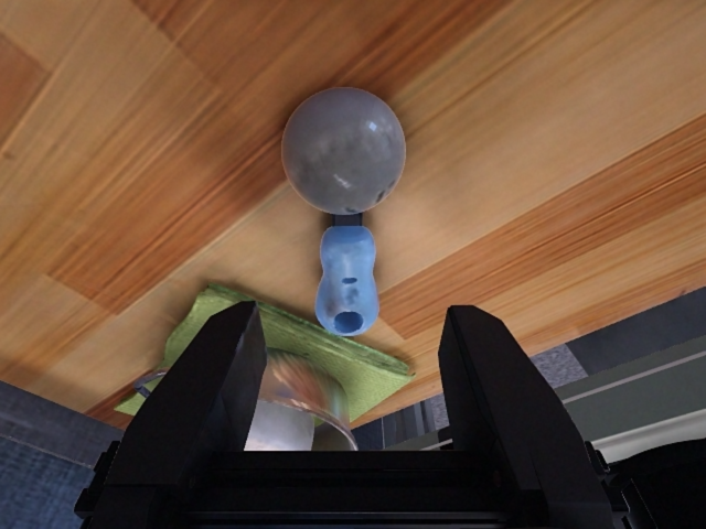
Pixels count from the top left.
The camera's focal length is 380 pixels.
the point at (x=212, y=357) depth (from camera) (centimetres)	8.4
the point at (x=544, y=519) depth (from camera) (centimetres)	6.2
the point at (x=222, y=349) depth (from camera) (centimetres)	8.6
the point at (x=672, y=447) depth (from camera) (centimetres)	23.6
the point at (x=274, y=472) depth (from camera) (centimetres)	7.3
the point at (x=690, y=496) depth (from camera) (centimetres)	22.0
